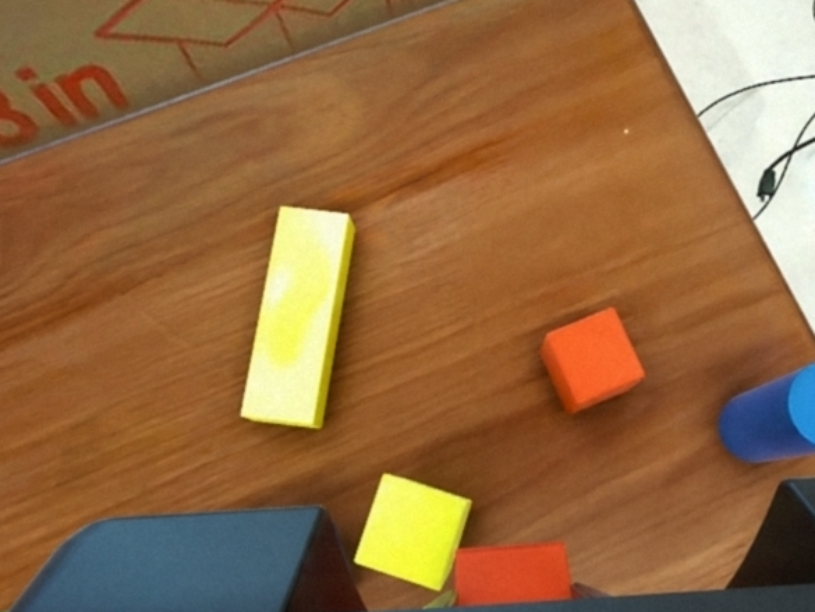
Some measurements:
longest dimension the yellow flat block at (x=301, y=377)
Measure in m. Answer in JSON.
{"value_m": 0.090}
Tell me the width of the yellow flat block at (x=301, y=377) in the real world. Measure in m. Answer in JSON.
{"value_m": 0.031}
Camera distance of the blue cylinder at (x=786, y=421)? Measure in m. Answer in JSON.
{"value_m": 0.202}
How far back from the lens is the red cube at (x=603, y=347)? Measure in m. Answer in JSON.
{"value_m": 0.234}
